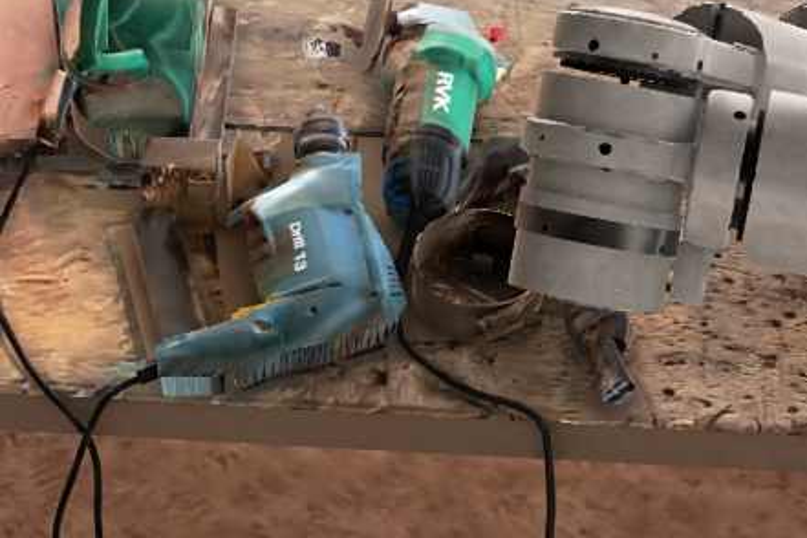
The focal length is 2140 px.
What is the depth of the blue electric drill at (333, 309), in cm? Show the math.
Physical span ≈ 13.2 cm
Edge pixels: (249, 255), (383, 342)
Span in pixels = sqrt((383 - 249)^2 + (342 - 255)^2) = 160 px
Distance from the camera = focal length * physical span / span in pixels = 2140 * 13.2 / 160 = 176.6 cm
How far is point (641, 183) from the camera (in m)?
1.105
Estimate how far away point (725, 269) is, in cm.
179.3
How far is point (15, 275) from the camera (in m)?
1.730
